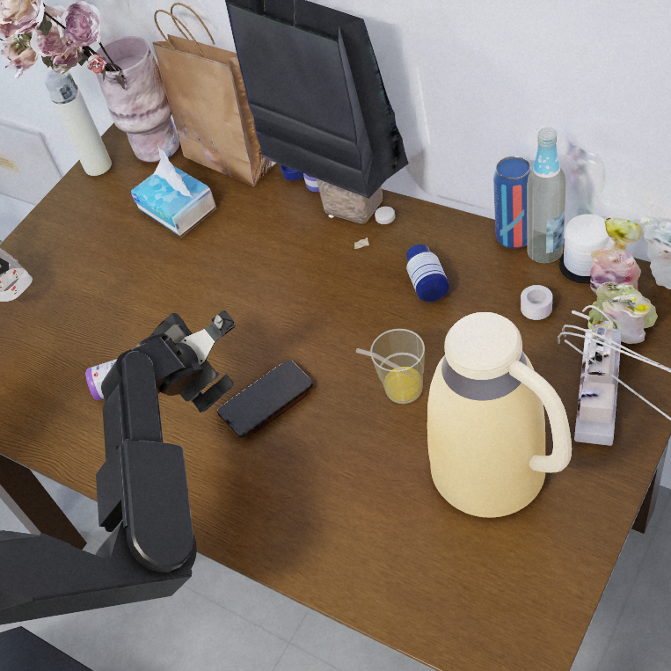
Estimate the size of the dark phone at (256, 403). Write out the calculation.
True size ≈ 15.7 cm
Endpoints: (226, 425), (302, 370)
Size in the image = √((302 - 226)² + (425 - 370)²) = 94 px
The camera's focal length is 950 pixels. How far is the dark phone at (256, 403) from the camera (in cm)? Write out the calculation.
Distance from the camera = focal length × true size / size in the image = 950 × 15.7 / 94 = 158.7 cm
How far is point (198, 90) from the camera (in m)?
1.853
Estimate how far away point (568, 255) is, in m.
1.608
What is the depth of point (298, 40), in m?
1.490
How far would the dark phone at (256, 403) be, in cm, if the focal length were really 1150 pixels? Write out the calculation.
Distance from the camera = focal length × true size / size in the image = 1150 × 15.7 / 94 = 192.1 cm
